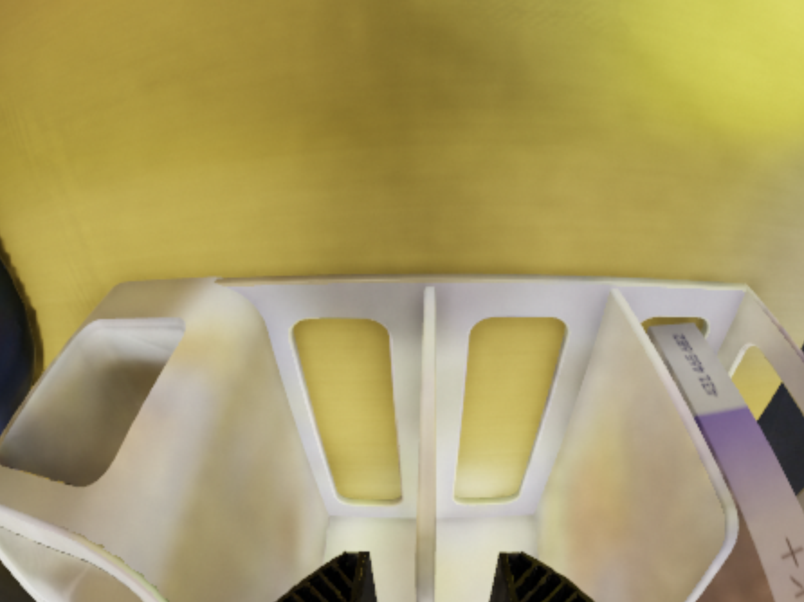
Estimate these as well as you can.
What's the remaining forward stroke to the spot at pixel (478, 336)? approximately 12.9 cm
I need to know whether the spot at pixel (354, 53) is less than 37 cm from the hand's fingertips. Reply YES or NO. YES
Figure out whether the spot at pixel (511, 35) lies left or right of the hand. right
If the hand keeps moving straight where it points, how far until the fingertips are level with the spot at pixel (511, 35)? approximately 9.2 cm
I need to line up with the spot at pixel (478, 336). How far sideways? right 2.3 cm
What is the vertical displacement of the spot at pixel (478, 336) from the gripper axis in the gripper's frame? up 1.1 cm
